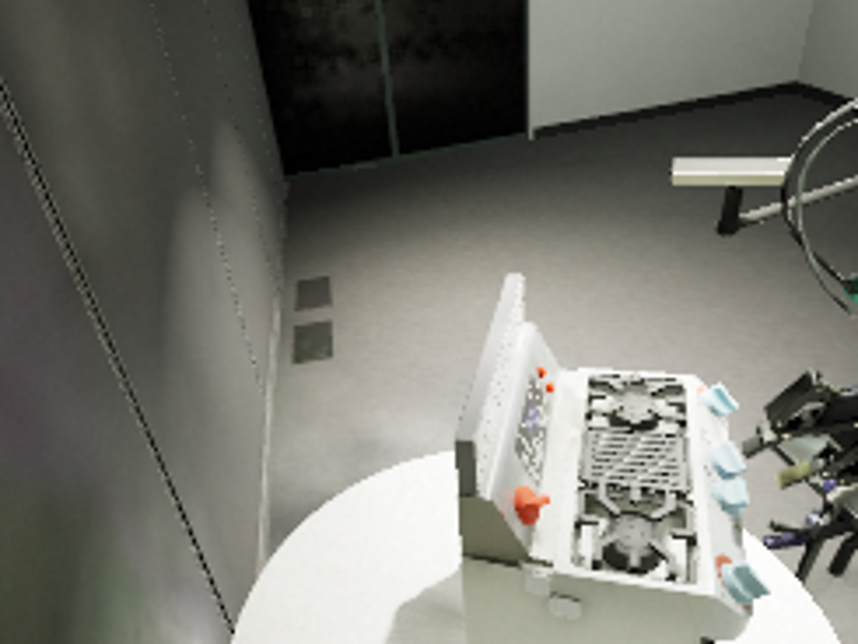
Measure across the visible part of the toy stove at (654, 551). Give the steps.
Physical size ≈ 31.2 cm
Edge pixels: (458, 488), (769, 588)
Apparent size = √((769 − 458)² + (588 − 488)²) = 327 px
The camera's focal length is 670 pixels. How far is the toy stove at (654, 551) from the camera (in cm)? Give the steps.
Distance from the camera = focal length × physical size ÷ apparent size = 670 × 31.2 ÷ 327 = 63.9 cm
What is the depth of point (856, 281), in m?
0.65
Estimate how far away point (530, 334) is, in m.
0.91
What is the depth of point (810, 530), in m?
1.14
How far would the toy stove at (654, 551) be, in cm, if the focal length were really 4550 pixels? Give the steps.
Distance from the camera = focal length × physical size ÷ apparent size = 4550 × 31.2 ÷ 327 = 434.1 cm
